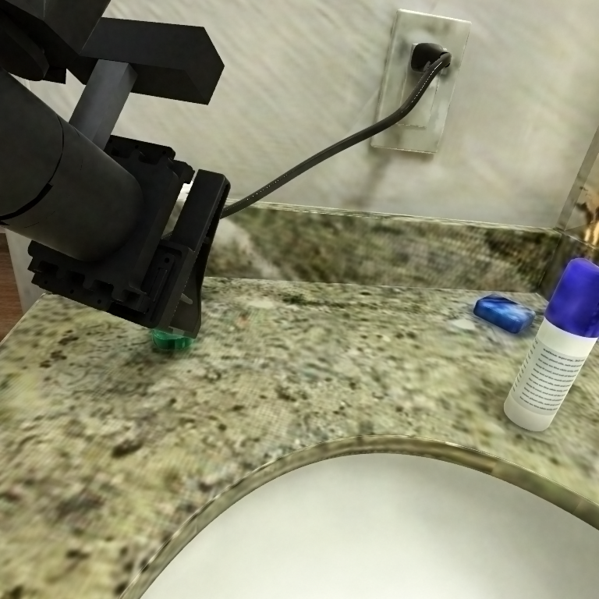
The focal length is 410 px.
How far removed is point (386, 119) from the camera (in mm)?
318

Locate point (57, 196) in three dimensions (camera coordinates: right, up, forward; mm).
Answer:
(-104, 44, 176)

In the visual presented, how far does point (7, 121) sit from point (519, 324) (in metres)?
0.42

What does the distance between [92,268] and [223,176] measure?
3.56 inches

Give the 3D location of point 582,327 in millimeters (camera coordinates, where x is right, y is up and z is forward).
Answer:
(170, -17, 247)

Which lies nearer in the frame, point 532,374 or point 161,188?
point 161,188

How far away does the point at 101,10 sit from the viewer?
0.17m

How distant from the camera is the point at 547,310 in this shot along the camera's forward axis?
0.873 ft

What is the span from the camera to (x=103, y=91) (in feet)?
0.69

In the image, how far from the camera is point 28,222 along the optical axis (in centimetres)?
17.9

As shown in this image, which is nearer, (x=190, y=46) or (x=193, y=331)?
(x=190, y=46)

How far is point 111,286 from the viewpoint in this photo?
22.4 centimetres

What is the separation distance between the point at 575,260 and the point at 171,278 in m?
0.24

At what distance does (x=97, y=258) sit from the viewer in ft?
0.73

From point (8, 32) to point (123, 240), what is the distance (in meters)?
0.10

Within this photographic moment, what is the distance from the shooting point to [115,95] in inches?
8.18

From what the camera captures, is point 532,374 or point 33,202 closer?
point 33,202

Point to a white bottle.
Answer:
[533,383]

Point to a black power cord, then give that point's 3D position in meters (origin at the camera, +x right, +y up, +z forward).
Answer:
[440,59], at (0.111, 0.189, 0.324)
